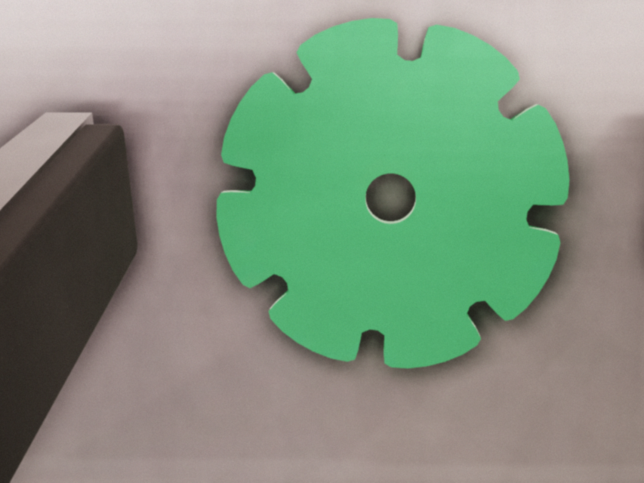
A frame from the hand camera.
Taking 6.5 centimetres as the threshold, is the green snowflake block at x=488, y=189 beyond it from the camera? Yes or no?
Yes.

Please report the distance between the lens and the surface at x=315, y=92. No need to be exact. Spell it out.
Nine centimetres.

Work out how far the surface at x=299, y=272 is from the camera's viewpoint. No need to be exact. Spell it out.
Nine centimetres.

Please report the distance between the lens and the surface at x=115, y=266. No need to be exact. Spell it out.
Eight centimetres.

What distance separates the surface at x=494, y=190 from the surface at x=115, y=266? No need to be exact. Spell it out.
Four centimetres.

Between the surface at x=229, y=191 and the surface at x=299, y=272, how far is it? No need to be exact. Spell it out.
One centimetre.

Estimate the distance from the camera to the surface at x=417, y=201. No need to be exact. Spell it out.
Nine centimetres.

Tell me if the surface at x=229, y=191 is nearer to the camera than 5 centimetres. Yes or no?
No.

